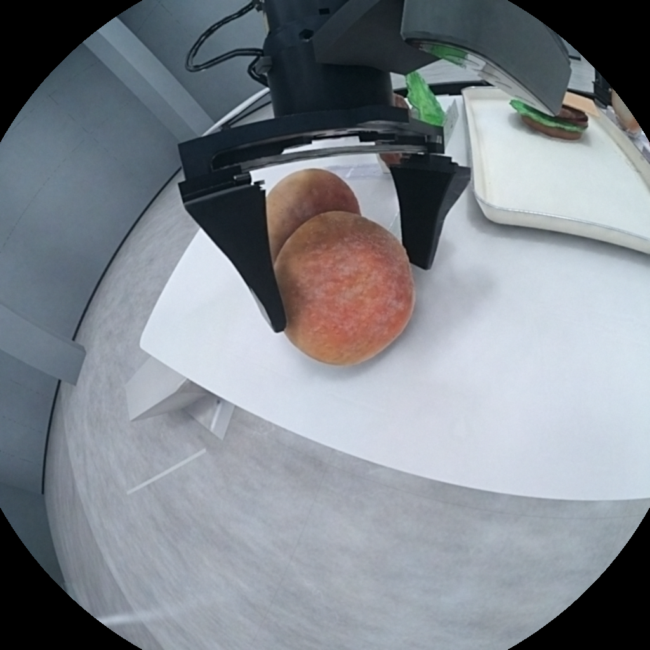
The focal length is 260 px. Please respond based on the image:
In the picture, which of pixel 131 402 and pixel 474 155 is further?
pixel 131 402

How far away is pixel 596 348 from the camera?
98mm

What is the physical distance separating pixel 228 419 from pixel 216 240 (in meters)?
1.271

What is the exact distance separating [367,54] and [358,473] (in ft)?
3.210

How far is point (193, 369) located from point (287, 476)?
856 mm

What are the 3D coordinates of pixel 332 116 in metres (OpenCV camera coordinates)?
(0.003, -0.075, 0.072)

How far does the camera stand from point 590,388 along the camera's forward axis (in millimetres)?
93

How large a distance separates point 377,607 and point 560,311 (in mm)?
1090

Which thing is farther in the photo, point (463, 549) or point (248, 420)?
point (248, 420)

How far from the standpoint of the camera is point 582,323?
0.359 ft

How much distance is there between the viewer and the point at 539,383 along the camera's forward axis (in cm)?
11.3

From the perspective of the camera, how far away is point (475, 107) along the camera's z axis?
10.04 inches

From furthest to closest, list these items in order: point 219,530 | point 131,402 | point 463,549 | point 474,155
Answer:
point 131,402
point 219,530
point 463,549
point 474,155

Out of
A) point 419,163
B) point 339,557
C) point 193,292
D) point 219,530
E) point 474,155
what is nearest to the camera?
point 419,163

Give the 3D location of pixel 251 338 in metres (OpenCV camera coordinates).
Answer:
(-0.070, 0.012, 0.235)

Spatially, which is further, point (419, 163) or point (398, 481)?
point (398, 481)

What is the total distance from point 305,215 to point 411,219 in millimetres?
70

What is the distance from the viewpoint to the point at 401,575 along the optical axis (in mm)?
548

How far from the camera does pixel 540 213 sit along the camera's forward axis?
0.126 m

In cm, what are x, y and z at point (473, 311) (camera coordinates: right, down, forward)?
(10.0, -0.9, 15.3)

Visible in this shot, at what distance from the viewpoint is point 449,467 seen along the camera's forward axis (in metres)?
0.120

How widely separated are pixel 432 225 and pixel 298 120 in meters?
0.104

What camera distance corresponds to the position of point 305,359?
0.647ft
